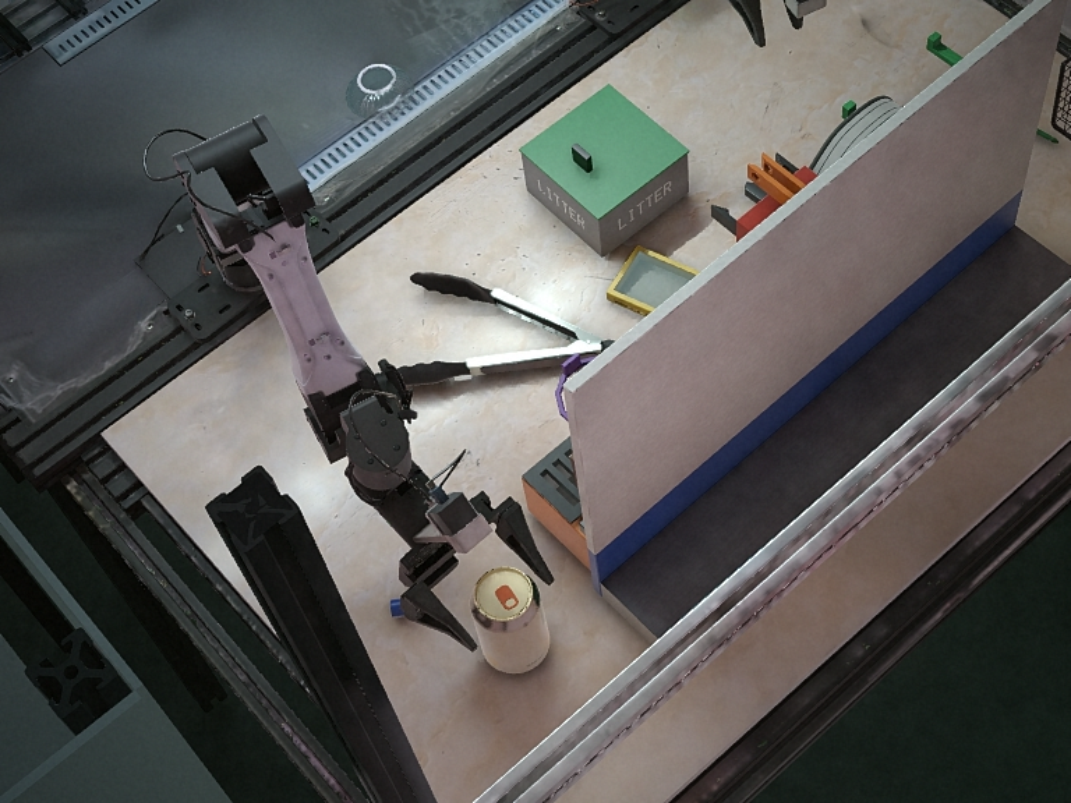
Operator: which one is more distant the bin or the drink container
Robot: The bin.
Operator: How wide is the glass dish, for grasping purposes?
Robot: 8 centimeters.
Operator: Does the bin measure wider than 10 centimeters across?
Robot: Yes.
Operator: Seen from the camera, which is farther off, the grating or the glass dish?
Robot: The glass dish.
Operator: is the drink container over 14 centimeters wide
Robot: No.
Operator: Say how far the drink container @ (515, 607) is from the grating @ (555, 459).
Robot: 18 centimeters.
